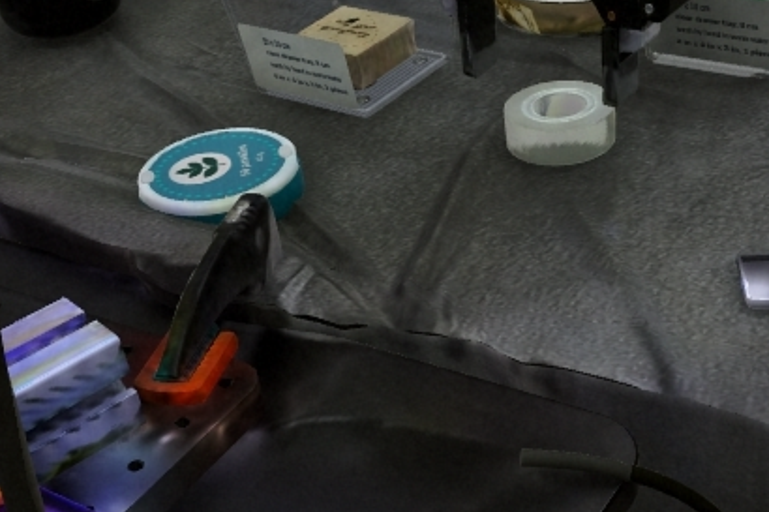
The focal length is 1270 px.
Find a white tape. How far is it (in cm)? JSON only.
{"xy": [556, 109], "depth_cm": 62.5}
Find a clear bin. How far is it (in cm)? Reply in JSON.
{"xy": [297, 19], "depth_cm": 63.4}
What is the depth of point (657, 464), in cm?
49.0
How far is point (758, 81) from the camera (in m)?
0.637
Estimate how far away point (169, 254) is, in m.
0.555
